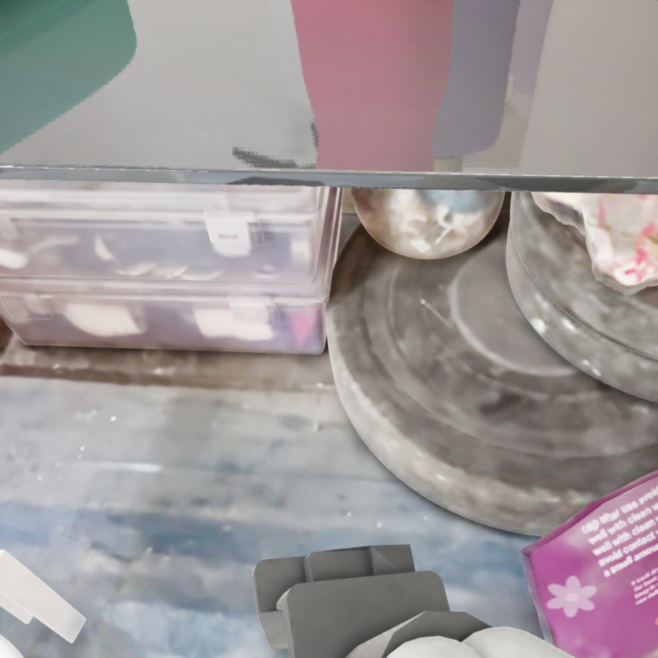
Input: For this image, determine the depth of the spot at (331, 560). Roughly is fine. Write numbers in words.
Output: thirty centimetres
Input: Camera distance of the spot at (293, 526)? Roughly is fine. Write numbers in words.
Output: forty-three centimetres
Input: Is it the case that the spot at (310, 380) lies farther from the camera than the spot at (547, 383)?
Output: yes
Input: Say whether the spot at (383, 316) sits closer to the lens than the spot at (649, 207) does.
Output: no
